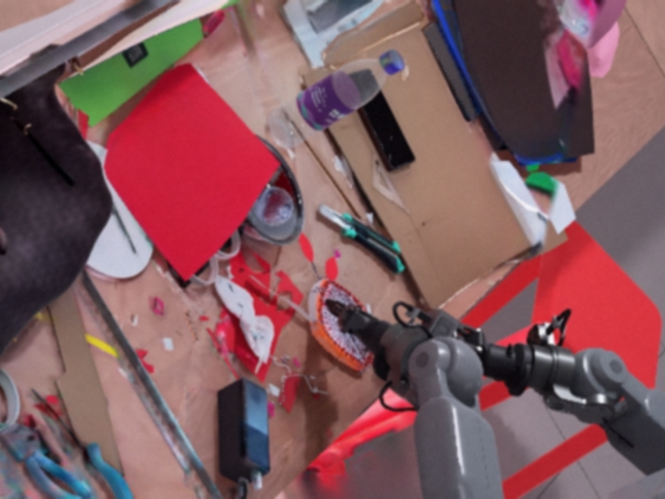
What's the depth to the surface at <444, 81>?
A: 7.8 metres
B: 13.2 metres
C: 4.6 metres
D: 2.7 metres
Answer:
C: 4.6 metres
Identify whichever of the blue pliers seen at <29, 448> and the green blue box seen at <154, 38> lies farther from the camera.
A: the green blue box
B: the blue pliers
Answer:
A: the green blue box
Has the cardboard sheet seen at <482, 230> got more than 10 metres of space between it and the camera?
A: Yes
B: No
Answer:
B: No
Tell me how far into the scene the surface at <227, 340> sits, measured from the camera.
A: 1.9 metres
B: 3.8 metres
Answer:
B: 3.8 metres
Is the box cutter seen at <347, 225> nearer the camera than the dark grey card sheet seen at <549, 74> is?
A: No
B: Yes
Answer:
B: Yes
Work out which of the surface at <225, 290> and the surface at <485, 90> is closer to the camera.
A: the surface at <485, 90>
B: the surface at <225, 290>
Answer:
B: the surface at <225, 290>
